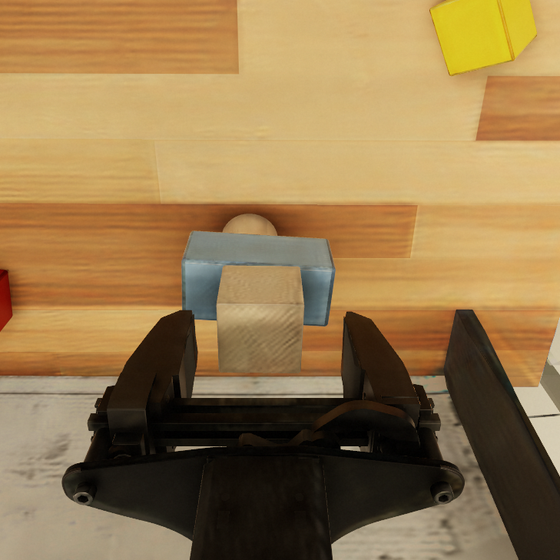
Q: Give the depth of the wooden cube at (255, 296) relative to the camera. In cm, please. A rough figure will do.
A: 18
Q: Is the spot at pixel (286, 475) further back in the scene than the yellow roof block at (504, 11)?
A: no
Q: Is distance camera to the spot at pixel (269, 268) smaller than 30 centimeters?
A: yes
Q: how far apart the wooden cube at (255, 296) and the yellow roof block at (504, 11)
In cm, please. A rough figure will do.
A: 14
Q: does the spot at pixel (372, 437) sit further than 20 centimeters away from the lens
A: no
Q: Report the depth value at the spot at pixel (78, 183). In cm, please. A rough figure will do.
A: 24
Q: Of the spot at pixel (183, 328) and the spot at pixel (444, 263), is the latter farther from the camera?
A: yes
